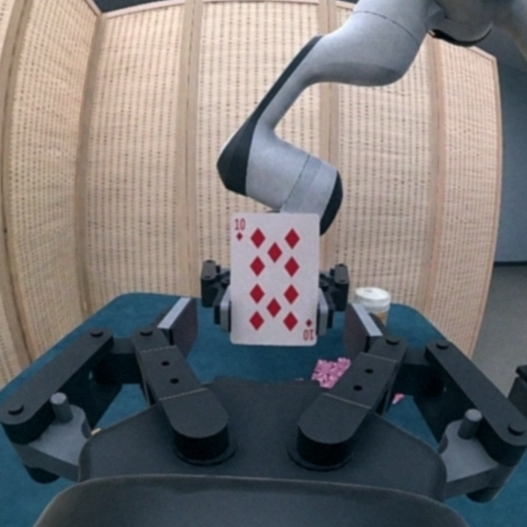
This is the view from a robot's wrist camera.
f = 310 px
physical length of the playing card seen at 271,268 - 0.087 m.
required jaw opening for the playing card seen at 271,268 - 0.057 m.
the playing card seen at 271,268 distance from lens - 0.200 m.
